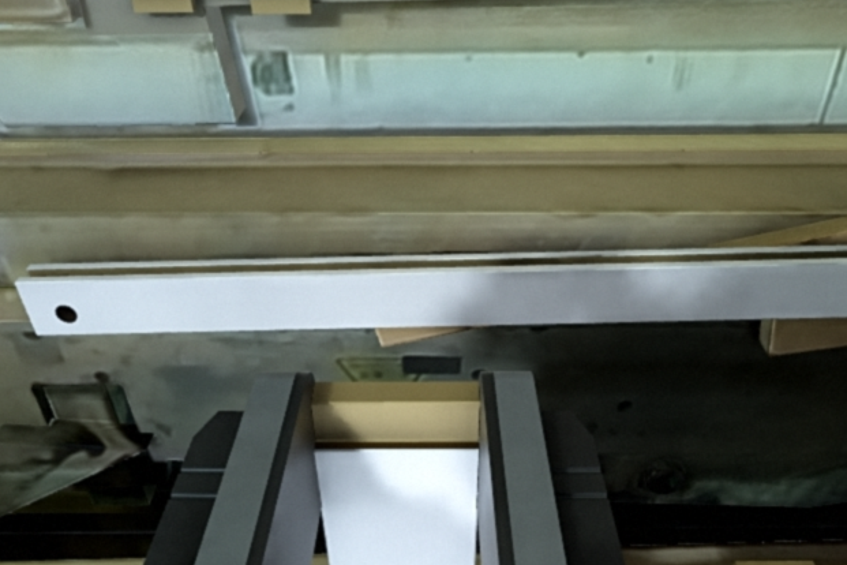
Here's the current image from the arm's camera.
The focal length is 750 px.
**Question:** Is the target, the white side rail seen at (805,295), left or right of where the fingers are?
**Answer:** To reach the white side rail seen at (805,295), the hand has to go right.

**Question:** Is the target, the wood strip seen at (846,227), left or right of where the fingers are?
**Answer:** To reach the wood strip seen at (846,227), the hand has to go right.

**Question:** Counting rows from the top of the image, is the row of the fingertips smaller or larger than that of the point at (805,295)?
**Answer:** The row number is larger for the fingertips.

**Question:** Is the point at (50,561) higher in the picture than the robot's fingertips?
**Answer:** No.

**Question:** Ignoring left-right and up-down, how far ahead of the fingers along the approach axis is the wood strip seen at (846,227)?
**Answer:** The remaining forward travel before the fingers are even with the wood strip seen at (846,227) is 17.8 centimetres.

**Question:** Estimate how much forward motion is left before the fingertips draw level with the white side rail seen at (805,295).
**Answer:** Moving straight along its axis, the tool tip reaches the level of the white side rail seen at (805,295) after 16.0 centimetres.

